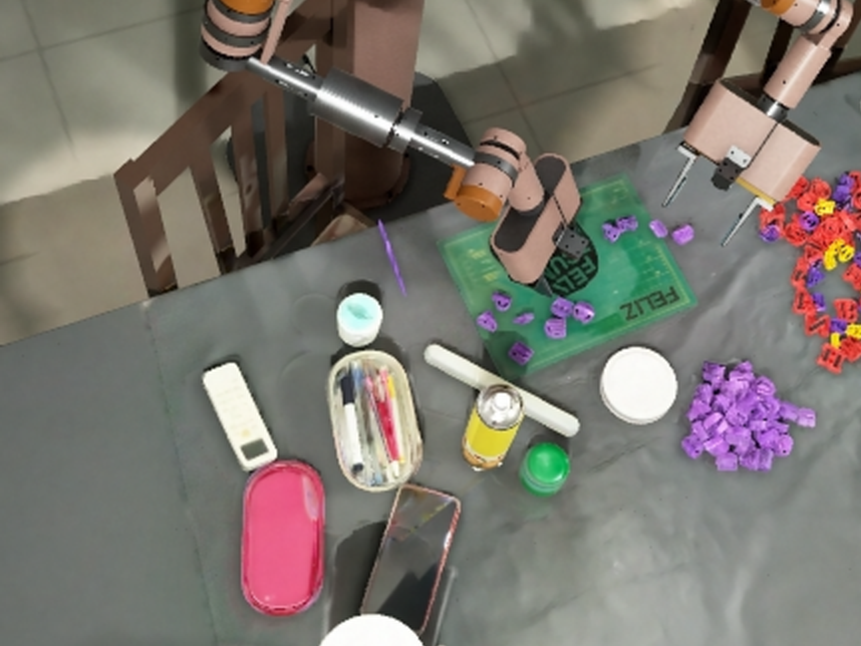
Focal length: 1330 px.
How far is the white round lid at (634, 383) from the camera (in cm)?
175.0
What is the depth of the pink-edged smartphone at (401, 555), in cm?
163.2
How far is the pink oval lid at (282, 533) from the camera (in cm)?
161.5
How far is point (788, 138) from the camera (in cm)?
156.8
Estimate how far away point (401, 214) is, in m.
2.675
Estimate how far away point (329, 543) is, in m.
1.622
